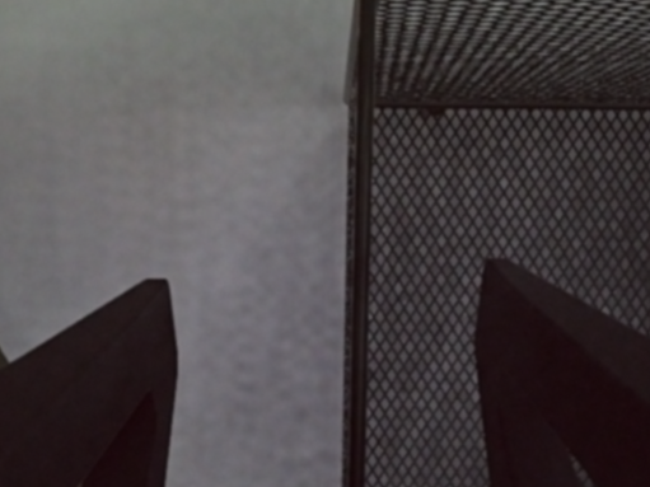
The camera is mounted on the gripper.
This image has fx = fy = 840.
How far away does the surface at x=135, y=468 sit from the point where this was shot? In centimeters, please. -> 9.1cm
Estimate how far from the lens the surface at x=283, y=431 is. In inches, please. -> 10.9in
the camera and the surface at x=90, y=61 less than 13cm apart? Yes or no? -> no
